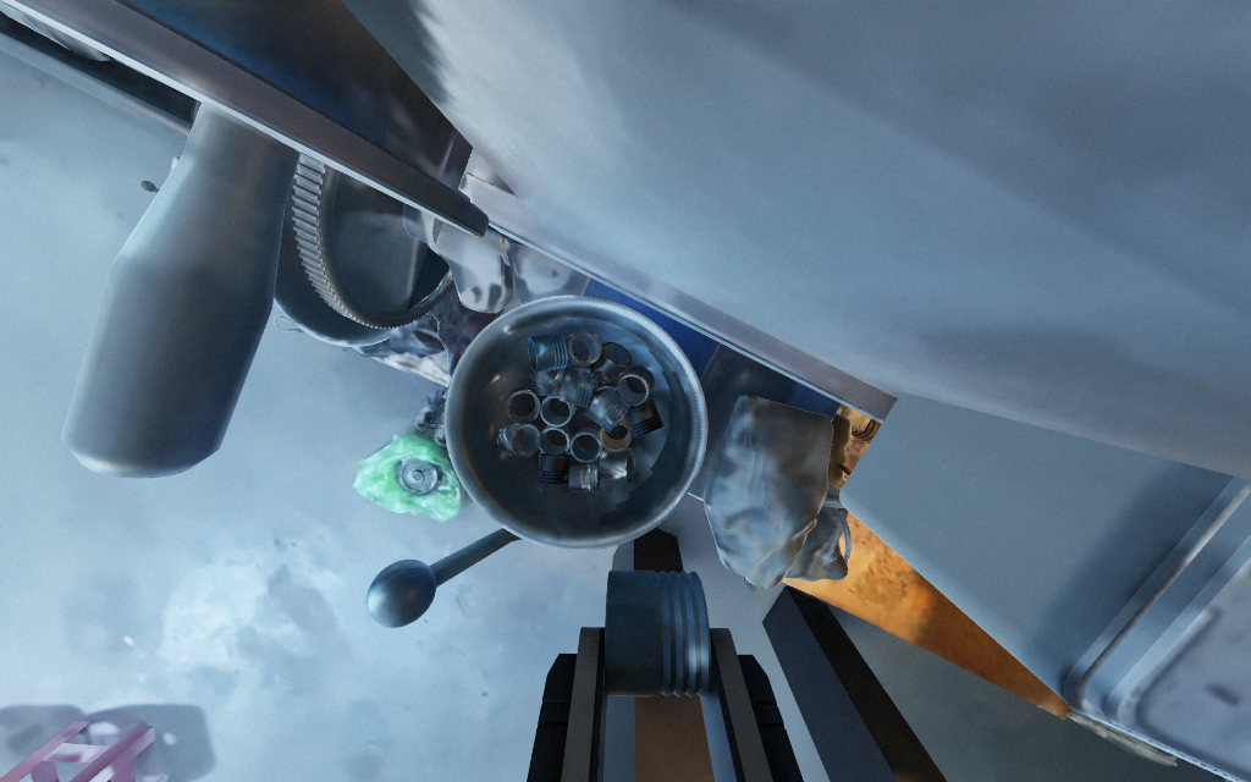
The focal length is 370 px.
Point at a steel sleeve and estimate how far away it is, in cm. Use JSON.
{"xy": [676, 655], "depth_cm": 8.8}
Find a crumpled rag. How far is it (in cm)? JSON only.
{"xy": [778, 469], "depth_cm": 27.6}
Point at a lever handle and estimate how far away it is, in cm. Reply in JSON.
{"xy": [392, 600], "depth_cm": 24.4}
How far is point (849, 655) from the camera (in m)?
0.926
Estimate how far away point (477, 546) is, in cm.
31.7
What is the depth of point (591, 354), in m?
0.317
